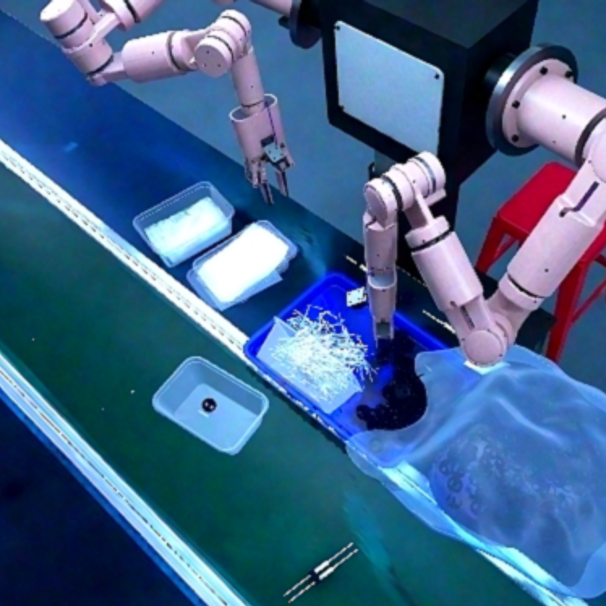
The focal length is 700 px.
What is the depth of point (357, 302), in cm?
112.3
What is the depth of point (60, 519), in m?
1.183
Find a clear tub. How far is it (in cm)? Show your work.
Pixel: (227, 423)
Endpoints: (170, 377), (254, 431)
Apparent size = sqrt((254 - 170)^2 + (431 - 377)^2) = 100 px
Actual size: about 18.2 cm
Depth = focal length * actual size / apparent size = 700 * 18.2 / 100 = 127.4 cm
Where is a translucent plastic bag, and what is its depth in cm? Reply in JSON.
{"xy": [554, 438], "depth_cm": 106.6}
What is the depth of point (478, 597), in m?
1.077
